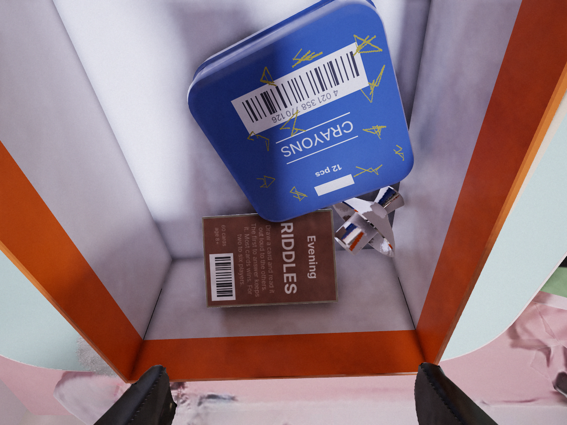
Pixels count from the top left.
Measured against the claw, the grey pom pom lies left.
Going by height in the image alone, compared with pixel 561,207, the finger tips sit lower.
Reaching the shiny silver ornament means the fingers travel 28 millimeters to the right, 13 millimeters up and 59 millimeters forward.
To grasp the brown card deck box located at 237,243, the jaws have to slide left.
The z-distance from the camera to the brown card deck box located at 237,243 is 138 millimeters.
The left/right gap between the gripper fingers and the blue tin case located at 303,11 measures 3 millimeters to the right.
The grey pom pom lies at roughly 188 millimeters from the camera.
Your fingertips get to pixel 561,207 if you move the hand 134 millimeters to the right, 13 millimeters up and 85 millimeters forward.
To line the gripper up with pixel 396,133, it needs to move 34 millimeters to the right.
